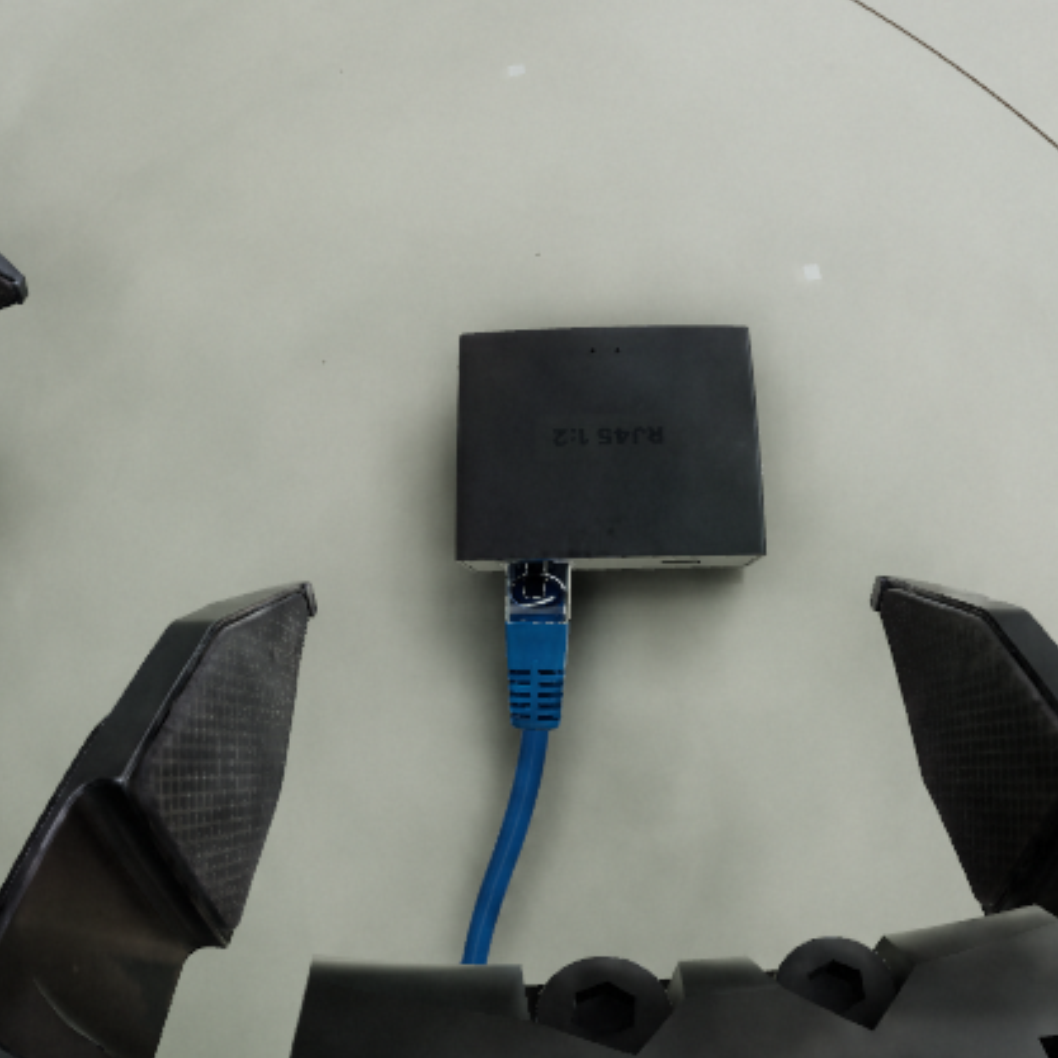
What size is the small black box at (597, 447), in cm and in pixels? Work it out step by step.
Real size ≈ 5.6 cm
Edges: (457, 447), (761, 447)
Size in pixels = 761 - 457 = 304 px
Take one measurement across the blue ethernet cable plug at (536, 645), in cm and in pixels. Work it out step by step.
Real size ≈ 1.2 cm
Edges: (504, 645), (568, 645)
Size in pixels = 568 - 504 = 64 px
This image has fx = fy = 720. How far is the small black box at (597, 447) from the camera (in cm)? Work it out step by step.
Distance = focal length × real size / size in pixels = 720 × 5.6 / 304 = 13.3 cm
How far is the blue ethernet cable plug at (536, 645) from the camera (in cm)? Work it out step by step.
Distance = focal length × real size / size in pixels = 720 × 1.2 / 64 = 13.5 cm
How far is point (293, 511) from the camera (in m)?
0.151
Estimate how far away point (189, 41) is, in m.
0.174
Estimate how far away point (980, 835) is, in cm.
7.0
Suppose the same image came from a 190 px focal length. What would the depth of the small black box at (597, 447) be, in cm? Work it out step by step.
Distance = focal length × real size / size in pixels = 190 × 5.6 / 304 = 3.5 cm
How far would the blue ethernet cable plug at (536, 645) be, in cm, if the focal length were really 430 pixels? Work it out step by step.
Distance = focal length × real size / size in pixels = 430 × 1.2 / 64 = 8.1 cm
